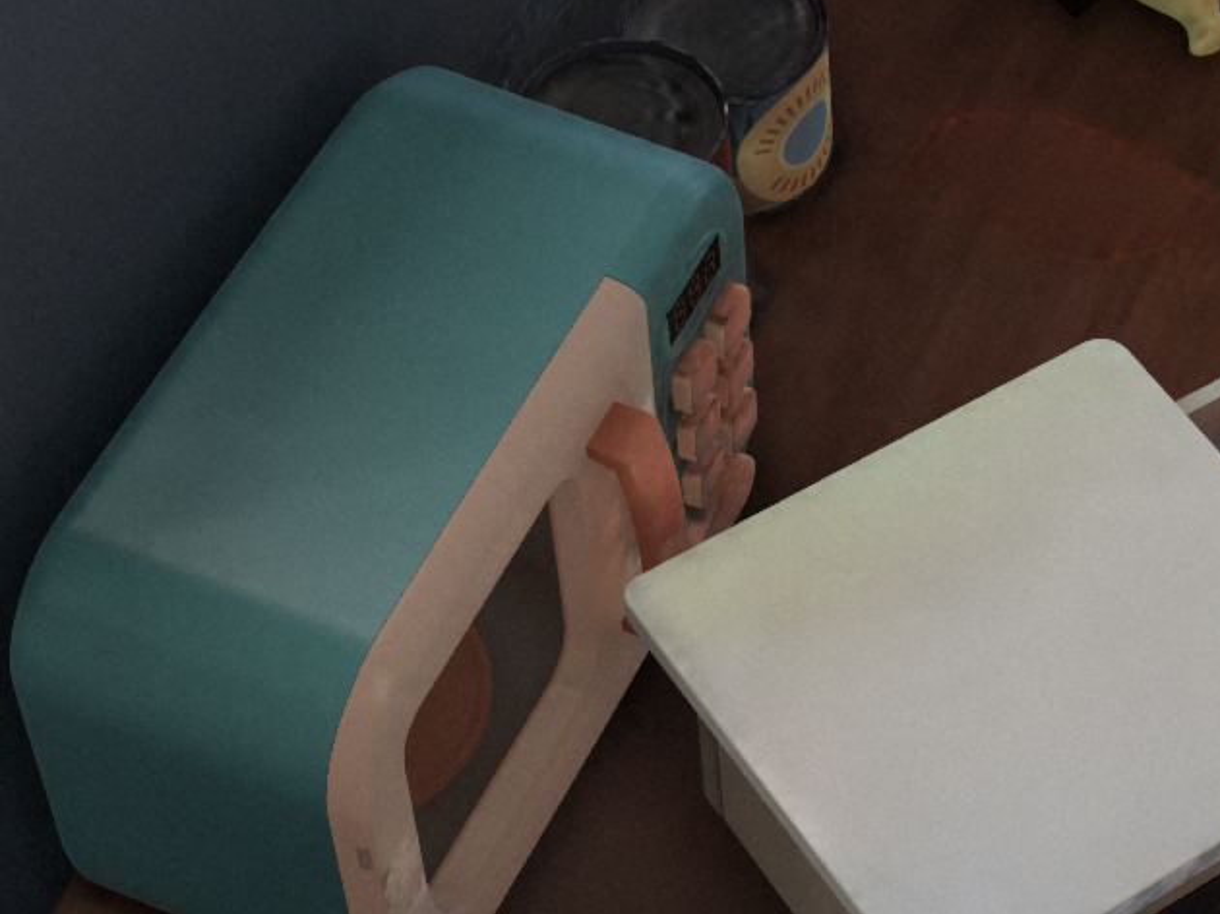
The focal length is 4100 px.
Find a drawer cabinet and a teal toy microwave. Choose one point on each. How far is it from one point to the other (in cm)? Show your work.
Drawer cabinet: at (1085, 552), depth: about 107.5 cm
Teal toy microwave: at (318, 591), depth: about 100.8 cm
Gap in the image plane: about 19.0 cm
Depth gap = 107.5 - 100.8 = 6.7 cm
Distance = sqrt(gap in the image plane^2 + depth gap^2) = sqrt(19.0^2 + 6.7^2) = 20.1 cm
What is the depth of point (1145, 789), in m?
1.025
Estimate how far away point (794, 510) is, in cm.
108.4
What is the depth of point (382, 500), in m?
1.026
